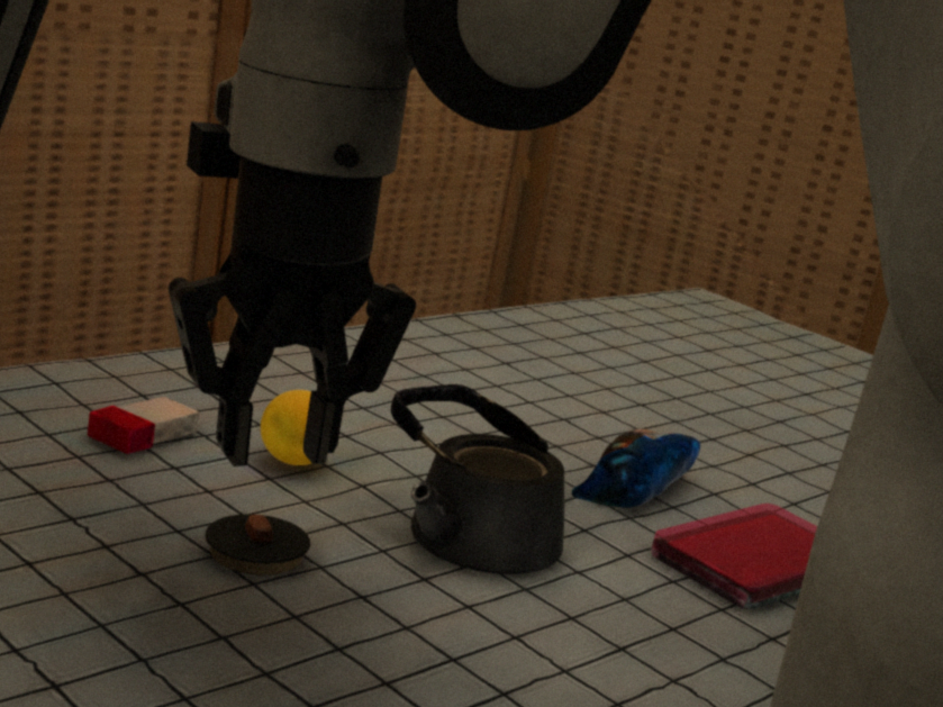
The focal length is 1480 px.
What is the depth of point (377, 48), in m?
0.740
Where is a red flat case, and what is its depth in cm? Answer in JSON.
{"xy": [752, 570], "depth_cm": 92.3}
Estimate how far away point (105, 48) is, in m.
1.354
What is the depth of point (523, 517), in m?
0.885
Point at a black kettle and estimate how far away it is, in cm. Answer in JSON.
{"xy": [478, 528], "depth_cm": 88.3}
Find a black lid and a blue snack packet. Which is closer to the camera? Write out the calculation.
Black lid: at (244, 535), depth ≈ 85.0 cm
Blue snack packet: at (645, 472), depth ≈ 101.1 cm
Comparison: 85.0 < 101.1
Answer: black lid
